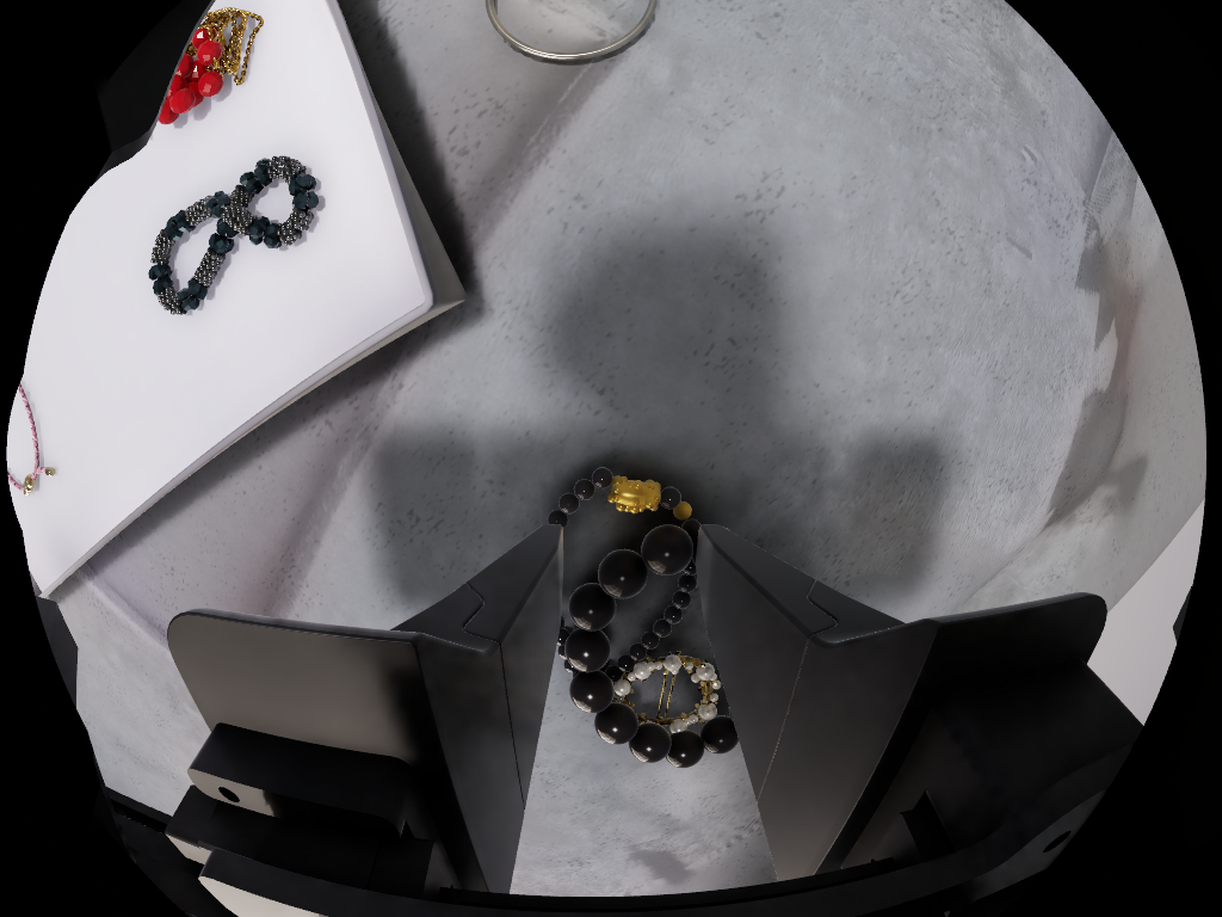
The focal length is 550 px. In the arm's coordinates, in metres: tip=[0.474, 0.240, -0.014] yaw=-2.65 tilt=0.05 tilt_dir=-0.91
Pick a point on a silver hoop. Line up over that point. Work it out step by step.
Silver hoop: at (503, 35)
Going straight down, the gripper lands at: (621, 470)
Error right in the picture ≈ -0.036 m
Error up in the picture ≈ 0.130 m
Picture right, in the arm's axes = (cos(yaw), sin(yaw)) = (cos(-2.65), sin(-2.65)) = (-0.882, -0.472)
Picture up, in the arm's axes = (-sin(yaw), cos(yaw)) = (0.472, -0.882)
Move = error right × picture right + error up × picture up = -0.036 × (-0.882, -0.472) + 0.130 × (0.472, -0.882) = (0.093, -0.098) m
Target = tip + move = (0.474, 0.240) + (0.093, -0.098) = (0.567, 0.142) m
Length of the move = √(0.093² + (-0.098)²) = 0.135 m
Lined up before the move (within 0.02 m)? 0.135 ≥ 0.02, so no
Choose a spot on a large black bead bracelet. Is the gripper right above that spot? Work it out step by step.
Large black bead bracelet: at (623, 565)
Going straight down, the gripper lands at: (621, 470)
Error right in the picture ≈ 0.001 m
Error up in the picture ≈ -0.026 m
Picture right, in the arm's axes = (cos(yaw), sin(yaw)) = (cos(-2.65), sin(-2.65)) = (-0.882, -0.472)
Picture up, in the arm's axes = (-sin(yaw), cos(yaw)) = (0.472, -0.882)
Move = error right × picture right + error up × picture up = 0.001 × (-0.882, -0.472) + (-0.026) × (0.472, -0.882) = (-0.013, 0.022) m
Target = tip + move = (0.474, 0.240) + (-0.013, 0.022) = (0.461, 0.262) m
Length of the move = √((-0.013)² + 0.022²) = 0.026 m
Lined up (within 0.02 m)? 0.026 ≥ 0.02, so no
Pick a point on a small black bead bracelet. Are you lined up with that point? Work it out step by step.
Small black bead bracelet: at (624, 499)
Going straight down, the gripper lands at: (621, 470)
Error right in the picture ≈ 0.001 m
Error up in the picture ≈ -0.006 m
Picture right, in the arm's axes = (cos(yaw), sin(yaw)) = (cos(-2.65), sin(-2.65)) = (-0.882, -0.472)
Picture up, in the arm's axes = (-sin(yaw), cos(yaw)) = (0.472, -0.882)
Move = error right × picture right + error up × picture up = 0.001 × (-0.882, -0.472) + (-0.006) × (0.472, -0.882) = (-0.004, 0.005) m
Target = tip + move = (0.474, 0.240) + (-0.004, 0.005) = (0.470, 0.245) m
Length of the move = √((-0.004)² + 0.005²) = 0.006 m
Lined up (within 0.02 m)? 0.006 < 0.02, so yes
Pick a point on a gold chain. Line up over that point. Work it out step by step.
Gold chain: at (216, 50)
Going straight down, the gripper lands at: (621, 470)
Error right in the picture ≈ -0.127 m
Error up in the picture ≈ 0.140 m
Picture right, in the arm's axes = (cos(yaw), sin(yaw)) = (cos(-2.65), sin(-2.65)) = (-0.882, -0.472)
Picture up, in the arm's axes = (-sin(yaw), cos(yaw)) = (0.472, -0.882)
Move = error right × picture right + error up × picture up = -0.127 × (-0.882, -0.472) + 0.140 × (0.472, -0.882) = (0.178, -0.064) m
Target = tip + move = (0.474, 0.240) + (0.178, -0.064) = (0.652, 0.176) m
Length of the move = √(0.178² + (-0.064)²) = 0.189 m
Lined up before the move (within 0.02 m)? 0.189 ≥ 0.02, so no
